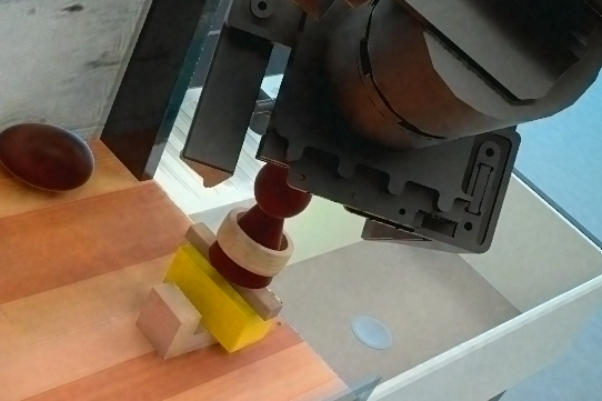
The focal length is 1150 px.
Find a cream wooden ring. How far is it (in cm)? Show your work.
Location: (236, 244)
Edge pixels: (222, 223), (287, 263)
Span in pixels = sqrt((287 - 222)**2 + (263 - 223)**2) = 76 px
Actual span ~ 4.1 cm
Distance from the camera = focal length * actual span / span in pixels = 1150 * 4.1 / 76 = 62.0 cm
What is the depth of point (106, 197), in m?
0.718
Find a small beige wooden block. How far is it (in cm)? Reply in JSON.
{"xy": [166, 332], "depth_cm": 62.1}
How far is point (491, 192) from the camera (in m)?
0.447
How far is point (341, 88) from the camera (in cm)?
39.0
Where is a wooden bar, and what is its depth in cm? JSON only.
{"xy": [268, 301], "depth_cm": 61.3}
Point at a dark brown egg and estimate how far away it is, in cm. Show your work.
Location: (34, 147)
Edge pixels: (34, 186), (54, 125)
Span in pixels = sqrt((54 - 34)**2 + (186 - 125)**2) = 64 px
Actual span ~ 3.8 cm
Distance from the camera = focal length * actual span / span in pixels = 1150 * 3.8 / 64 = 68.3 cm
